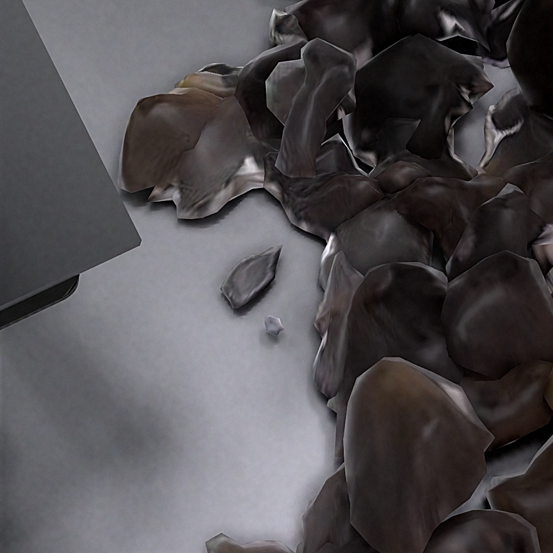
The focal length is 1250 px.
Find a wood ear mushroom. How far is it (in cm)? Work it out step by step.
Pixel: (417, 412)
Opposite edges: (368, 543), (442, 377)
Apparent span = sqrt((442 - 368)**2 + (543 - 377)**2) = 182 px
Actual span ~ 3.8 cm
Distance = focal length * actual span / apparent span = 1250 * 3.8 / 182 = 26.1 cm
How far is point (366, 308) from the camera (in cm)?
28.8
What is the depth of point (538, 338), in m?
0.280
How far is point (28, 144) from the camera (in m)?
0.227
